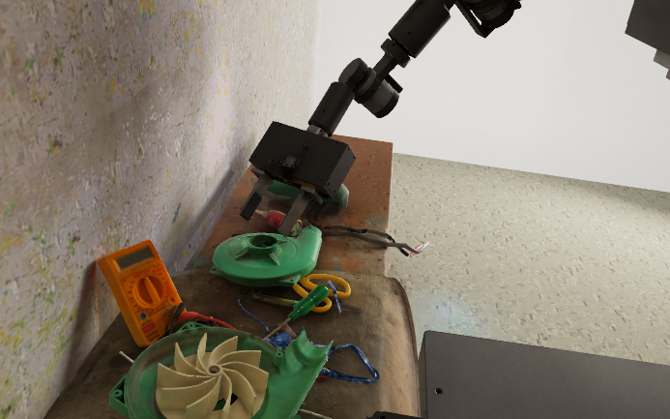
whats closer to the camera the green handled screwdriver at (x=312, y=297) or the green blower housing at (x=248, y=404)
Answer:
the green blower housing
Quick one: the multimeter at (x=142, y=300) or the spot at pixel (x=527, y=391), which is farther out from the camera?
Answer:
the spot at pixel (x=527, y=391)
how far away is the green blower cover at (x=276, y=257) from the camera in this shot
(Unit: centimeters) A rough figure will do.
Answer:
87 cm
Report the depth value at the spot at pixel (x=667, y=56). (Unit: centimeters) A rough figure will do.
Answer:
53 cm
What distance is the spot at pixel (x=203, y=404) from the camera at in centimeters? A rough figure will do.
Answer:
50 cm
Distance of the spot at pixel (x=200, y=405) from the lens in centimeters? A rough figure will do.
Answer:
50 cm
